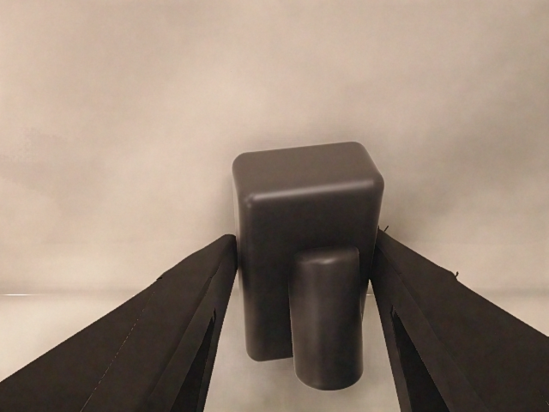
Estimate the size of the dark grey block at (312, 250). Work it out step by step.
Real span ≈ 5.9 cm
Edges: (306, 146), (321, 390)
Apparent span = √((321 − 306)² + (390 − 146)²) = 244 px
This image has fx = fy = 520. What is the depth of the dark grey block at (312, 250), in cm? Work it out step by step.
Depth = focal length × real span ÷ apparent span = 520 × 5.9 ÷ 244 = 12.6 cm
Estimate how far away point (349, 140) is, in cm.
14.3
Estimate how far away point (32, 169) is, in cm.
15.3
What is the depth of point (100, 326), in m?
0.09
